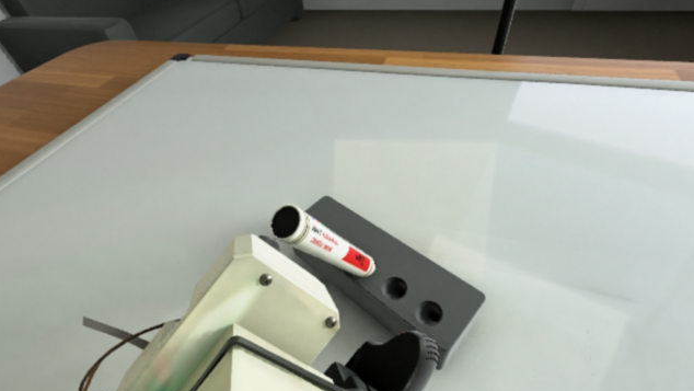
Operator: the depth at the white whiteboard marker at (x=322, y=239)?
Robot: Around 16.3 cm.
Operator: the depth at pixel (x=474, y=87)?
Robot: Around 46.1 cm.
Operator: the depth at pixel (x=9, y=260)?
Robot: Around 30.0 cm.
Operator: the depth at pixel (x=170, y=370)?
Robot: Around 10.2 cm.
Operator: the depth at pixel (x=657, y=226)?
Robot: Around 28.6 cm.
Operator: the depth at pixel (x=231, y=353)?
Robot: Around 9.1 cm.
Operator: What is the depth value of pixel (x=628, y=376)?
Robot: The camera is 21.0 cm from pixel (x=628, y=376).
